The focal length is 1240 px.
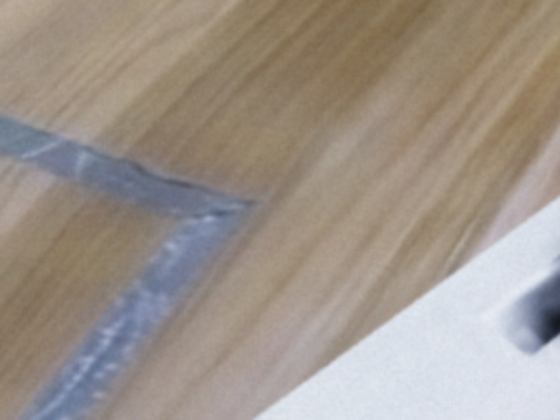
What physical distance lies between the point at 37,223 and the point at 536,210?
7.24 inches

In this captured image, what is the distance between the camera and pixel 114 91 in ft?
1.691

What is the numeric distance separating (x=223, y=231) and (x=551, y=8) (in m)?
0.169

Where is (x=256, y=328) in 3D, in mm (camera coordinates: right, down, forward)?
(-8, 39, 414)

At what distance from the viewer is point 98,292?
0.438 meters

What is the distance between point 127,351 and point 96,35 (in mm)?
181

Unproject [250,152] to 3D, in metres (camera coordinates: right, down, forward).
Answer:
(-0.011, -0.022, 0.475)

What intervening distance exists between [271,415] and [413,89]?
0.191 m

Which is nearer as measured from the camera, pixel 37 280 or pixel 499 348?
pixel 499 348

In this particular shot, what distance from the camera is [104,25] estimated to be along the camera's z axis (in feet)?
1.801

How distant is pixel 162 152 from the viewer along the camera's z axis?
0.483 metres

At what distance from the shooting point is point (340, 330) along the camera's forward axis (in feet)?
1.335

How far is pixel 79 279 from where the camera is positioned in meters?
0.444

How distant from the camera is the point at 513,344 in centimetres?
33.3

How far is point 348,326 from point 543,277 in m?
0.082

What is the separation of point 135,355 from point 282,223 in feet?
0.237

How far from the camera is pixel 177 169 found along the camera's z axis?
1.558 ft

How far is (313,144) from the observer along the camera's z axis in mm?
471

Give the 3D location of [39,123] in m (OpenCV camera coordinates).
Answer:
(-0.098, -0.035, 0.509)
